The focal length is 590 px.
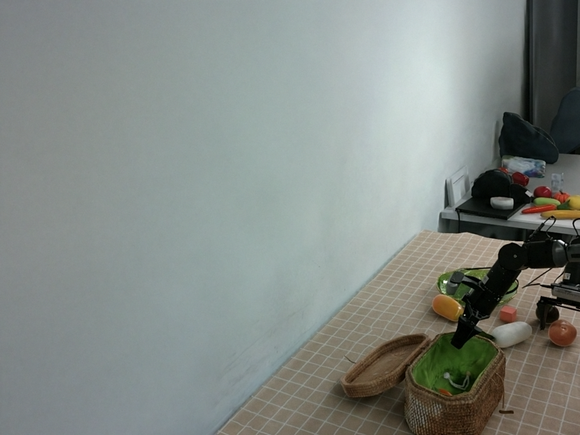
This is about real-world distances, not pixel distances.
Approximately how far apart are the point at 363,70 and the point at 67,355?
123.1 cm

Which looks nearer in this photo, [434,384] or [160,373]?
[160,373]

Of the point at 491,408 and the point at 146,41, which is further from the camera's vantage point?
the point at 491,408

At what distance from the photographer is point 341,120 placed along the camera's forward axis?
68.05 inches

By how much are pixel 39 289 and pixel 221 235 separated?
45.7cm

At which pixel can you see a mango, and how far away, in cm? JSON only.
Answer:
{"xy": [444, 305], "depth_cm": 172.0}

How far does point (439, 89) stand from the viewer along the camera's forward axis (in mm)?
2458

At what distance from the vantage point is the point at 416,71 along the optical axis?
2.20m

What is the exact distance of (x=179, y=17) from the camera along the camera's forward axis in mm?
1107

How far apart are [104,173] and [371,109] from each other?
1104 mm

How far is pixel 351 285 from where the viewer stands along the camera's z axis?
193.5cm

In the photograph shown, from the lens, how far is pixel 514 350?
1561 millimetres

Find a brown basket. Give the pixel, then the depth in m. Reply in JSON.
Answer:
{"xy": [480, 360], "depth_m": 1.406}

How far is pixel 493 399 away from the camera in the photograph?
1.30 m

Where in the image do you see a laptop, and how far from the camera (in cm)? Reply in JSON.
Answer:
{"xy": [471, 205], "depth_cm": 264.2}

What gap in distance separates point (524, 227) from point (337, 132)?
1.18m

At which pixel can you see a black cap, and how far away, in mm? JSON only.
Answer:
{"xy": [494, 185], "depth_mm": 2676}

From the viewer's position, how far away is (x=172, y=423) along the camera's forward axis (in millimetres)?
1235

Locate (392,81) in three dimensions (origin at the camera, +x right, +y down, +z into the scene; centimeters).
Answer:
(35.0, -46.7, 201.4)

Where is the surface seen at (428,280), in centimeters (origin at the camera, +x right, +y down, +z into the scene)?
(46.6, 21.1, 197.9)

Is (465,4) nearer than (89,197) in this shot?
No
